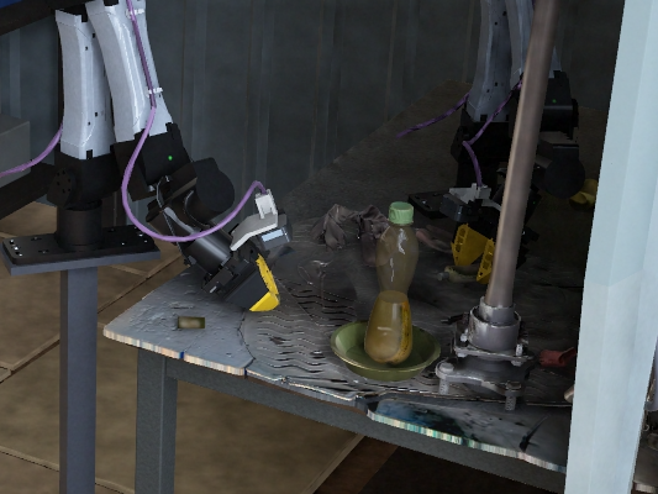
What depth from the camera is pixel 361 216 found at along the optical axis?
2345 millimetres

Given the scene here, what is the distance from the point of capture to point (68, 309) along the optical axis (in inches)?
88.51

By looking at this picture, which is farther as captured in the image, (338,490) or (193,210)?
(338,490)

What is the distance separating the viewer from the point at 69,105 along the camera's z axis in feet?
6.999

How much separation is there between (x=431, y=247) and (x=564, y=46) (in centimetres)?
172.6

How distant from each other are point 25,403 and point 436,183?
152.9 cm

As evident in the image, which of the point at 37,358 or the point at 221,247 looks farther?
the point at 37,358

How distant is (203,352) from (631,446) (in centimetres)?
57.6

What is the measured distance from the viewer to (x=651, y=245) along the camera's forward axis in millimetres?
1566

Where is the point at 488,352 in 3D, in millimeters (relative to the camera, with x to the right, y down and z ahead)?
(185, 123, 1900)

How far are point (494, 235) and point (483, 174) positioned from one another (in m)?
0.277

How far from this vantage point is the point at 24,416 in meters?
3.677

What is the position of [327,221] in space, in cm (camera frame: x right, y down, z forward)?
(-0.2, -3.6, 231.6)

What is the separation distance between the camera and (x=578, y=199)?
8.142 feet

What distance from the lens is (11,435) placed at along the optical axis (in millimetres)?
3601

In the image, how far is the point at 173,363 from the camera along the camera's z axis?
2069 millimetres

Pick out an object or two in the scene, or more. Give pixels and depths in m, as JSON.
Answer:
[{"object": "crumpled greyish scrap", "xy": [374, 226], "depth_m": 2.306}, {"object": "metal rod assembly", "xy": [495, 360], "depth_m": 1.910}, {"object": "plastic bottle", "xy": [393, 282], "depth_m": 1.936}]

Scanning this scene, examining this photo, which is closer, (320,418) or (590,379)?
(590,379)
